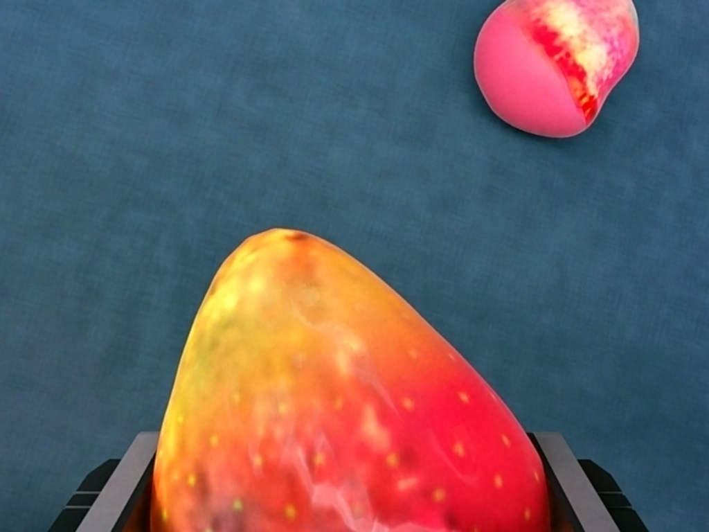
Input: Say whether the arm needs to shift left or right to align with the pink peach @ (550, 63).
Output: Right
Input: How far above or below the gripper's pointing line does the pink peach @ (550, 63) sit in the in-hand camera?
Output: Up by 8.5 centimeters
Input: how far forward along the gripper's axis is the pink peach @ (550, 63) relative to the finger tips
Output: 20.9 centimeters
